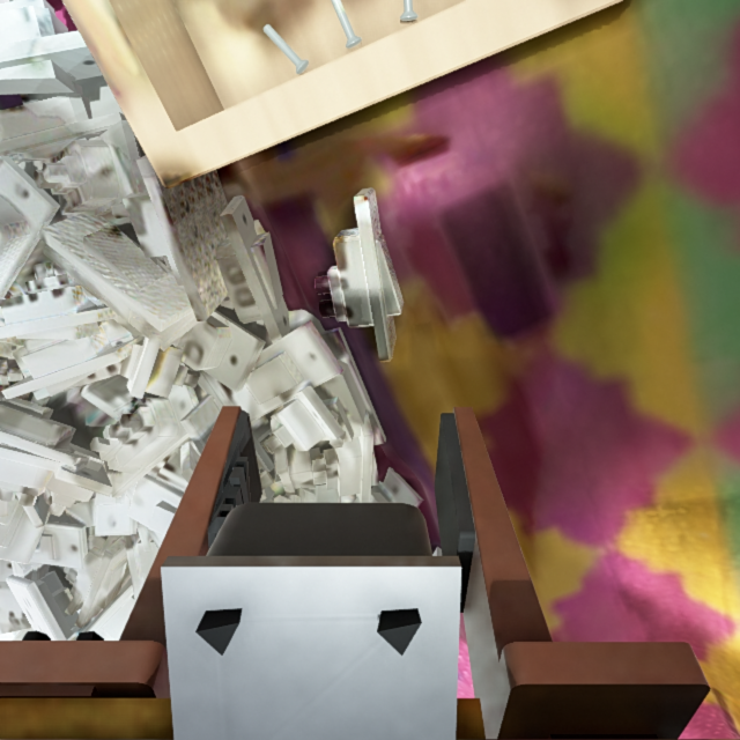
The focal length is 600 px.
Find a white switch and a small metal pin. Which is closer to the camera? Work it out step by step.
White switch: pixel (363, 298), depth ≈ 20.0 cm
Small metal pin: pixel (300, 67), depth ≈ 17.8 cm
Compare the depths: 17.8 < 20.0
Closer: small metal pin
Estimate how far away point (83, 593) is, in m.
0.30
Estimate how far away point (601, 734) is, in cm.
9.0
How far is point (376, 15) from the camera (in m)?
0.17
